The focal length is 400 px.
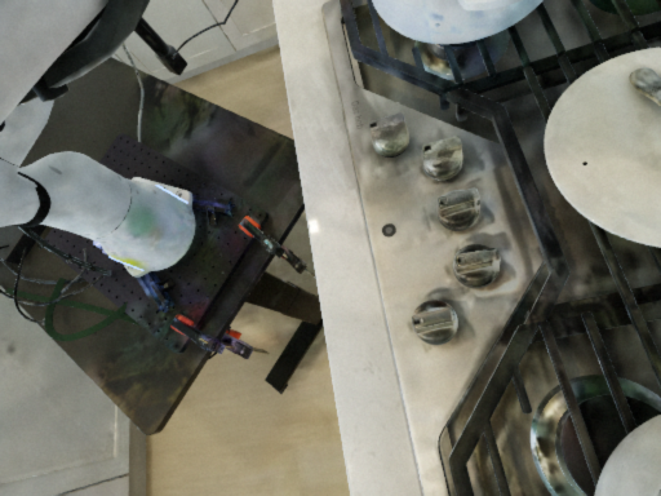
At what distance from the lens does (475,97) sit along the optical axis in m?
0.431

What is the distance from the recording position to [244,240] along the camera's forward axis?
0.732 m

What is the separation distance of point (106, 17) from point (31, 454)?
1.364 m

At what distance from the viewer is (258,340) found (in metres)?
1.475

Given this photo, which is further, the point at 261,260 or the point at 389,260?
the point at 261,260

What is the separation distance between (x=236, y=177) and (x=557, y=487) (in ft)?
2.249

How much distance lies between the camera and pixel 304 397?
1.366m

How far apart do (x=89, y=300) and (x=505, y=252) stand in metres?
0.793

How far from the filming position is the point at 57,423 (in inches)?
44.84

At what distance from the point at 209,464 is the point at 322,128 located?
4.336 feet

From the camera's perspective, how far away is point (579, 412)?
1.053 feet

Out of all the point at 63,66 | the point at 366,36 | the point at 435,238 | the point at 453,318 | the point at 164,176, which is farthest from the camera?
the point at 164,176

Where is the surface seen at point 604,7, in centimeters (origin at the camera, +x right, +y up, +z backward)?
(33.2, 29.2, -48.0)

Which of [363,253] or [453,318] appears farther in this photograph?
[363,253]

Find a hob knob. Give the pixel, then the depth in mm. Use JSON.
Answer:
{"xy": [456, 208], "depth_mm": 404}

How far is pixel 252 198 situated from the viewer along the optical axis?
76.8cm

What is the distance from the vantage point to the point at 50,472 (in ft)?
3.551

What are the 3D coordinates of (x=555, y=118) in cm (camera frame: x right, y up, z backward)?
(21.9, 12.6, -38.6)

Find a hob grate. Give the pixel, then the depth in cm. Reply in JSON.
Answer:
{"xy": [572, 324], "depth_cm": 35.9}
